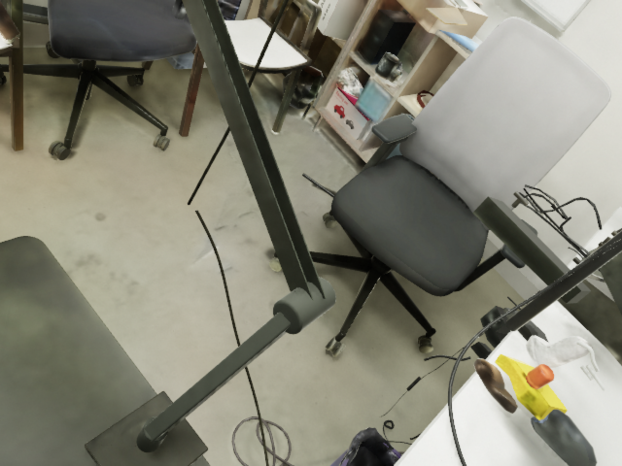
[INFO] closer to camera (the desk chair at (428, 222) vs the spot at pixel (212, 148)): The desk chair at (428, 222).
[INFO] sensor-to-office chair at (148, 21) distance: 1.8 m.
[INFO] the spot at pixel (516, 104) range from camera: 1.6 m.
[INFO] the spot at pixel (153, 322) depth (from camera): 1.6 m.
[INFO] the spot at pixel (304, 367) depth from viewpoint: 1.7 m.
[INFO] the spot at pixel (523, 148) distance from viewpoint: 1.6 m.
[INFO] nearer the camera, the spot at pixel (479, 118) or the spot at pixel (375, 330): The spot at pixel (479, 118).
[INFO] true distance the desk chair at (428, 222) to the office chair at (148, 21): 1.2 m.
